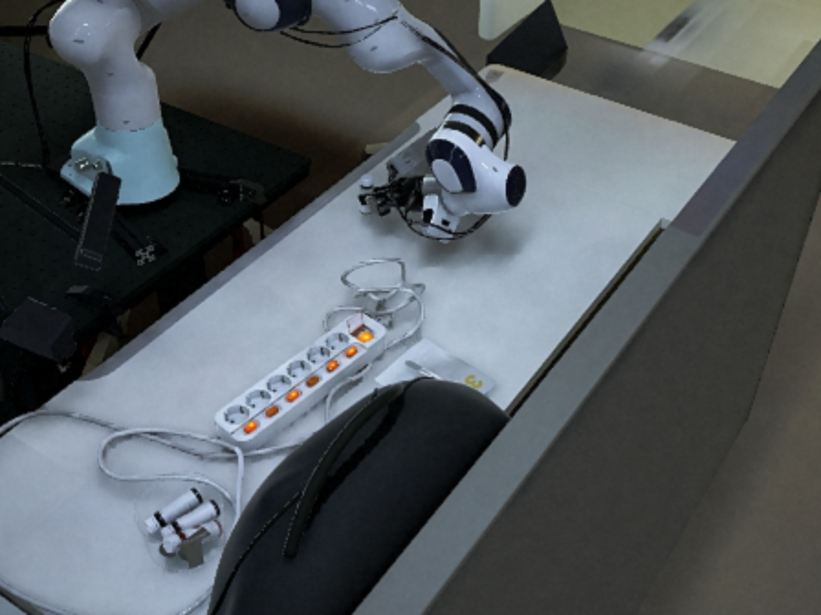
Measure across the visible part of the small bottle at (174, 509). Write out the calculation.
True size ≈ 6.8 cm
Opposite edges: (155, 523), (199, 493)
Apparent size = √((199 - 155)² + (523 - 493)²) = 53 px
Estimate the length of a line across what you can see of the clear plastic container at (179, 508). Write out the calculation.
True size ≈ 13.0 cm
Opposite edges: (179, 472), (179, 570)
Apparent size = 570 - 472 = 98 px
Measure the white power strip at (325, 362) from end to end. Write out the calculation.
True size ≈ 32.5 cm
Opposite edges: (222, 440), (382, 321)
Apparent size = √((382 - 222)² + (440 - 321)²) = 199 px
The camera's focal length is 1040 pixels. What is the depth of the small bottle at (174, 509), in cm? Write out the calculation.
Distance from the camera = focal length · true size / apparent size = 1040 · 6.8 / 53 = 133.4 cm
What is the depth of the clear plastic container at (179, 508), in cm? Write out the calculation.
Distance from the camera = focal length · true size / apparent size = 1040 · 13.0 / 98 = 138.0 cm
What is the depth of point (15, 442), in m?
1.530
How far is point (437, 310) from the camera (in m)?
1.785
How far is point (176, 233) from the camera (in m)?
1.879
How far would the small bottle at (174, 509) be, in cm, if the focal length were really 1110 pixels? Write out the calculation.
Distance from the camera = focal length · true size / apparent size = 1110 · 6.8 / 53 = 142.4 cm
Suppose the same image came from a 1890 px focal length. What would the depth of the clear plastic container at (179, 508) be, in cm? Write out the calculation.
Distance from the camera = focal length · true size / apparent size = 1890 · 13.0 / 98 = 250.7 cm
